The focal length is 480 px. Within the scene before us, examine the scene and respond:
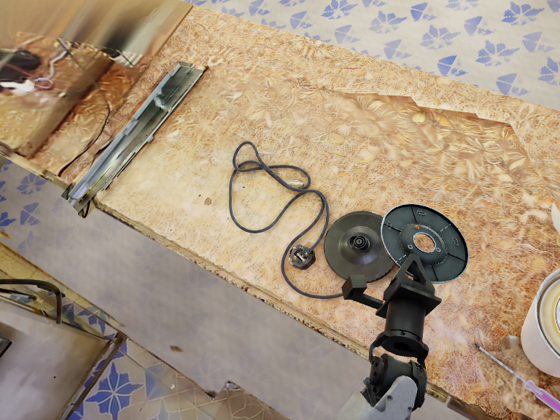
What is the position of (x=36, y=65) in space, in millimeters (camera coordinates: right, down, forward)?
(-728, -431, 1428)

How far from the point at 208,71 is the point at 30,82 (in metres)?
0.555

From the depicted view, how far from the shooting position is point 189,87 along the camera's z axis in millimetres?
1251

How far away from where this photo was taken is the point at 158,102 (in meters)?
1.274

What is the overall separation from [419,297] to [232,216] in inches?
18.35

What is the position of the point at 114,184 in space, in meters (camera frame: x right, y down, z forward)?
(-0.416, -0.065, 1.195)

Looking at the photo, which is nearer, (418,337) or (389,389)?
(389,389)

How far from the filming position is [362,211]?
1012mm

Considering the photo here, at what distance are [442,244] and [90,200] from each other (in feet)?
2.694

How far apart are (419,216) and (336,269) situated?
0.201 meters

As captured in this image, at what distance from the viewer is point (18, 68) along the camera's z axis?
1438mm

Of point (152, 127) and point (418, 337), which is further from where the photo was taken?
point (152, 127)

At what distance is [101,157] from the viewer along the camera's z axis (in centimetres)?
122.2

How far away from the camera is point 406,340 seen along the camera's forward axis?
0.691 metres

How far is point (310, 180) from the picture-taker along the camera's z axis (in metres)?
1.073

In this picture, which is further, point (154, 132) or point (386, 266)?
point (154, 132)

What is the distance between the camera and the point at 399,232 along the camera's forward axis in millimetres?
844

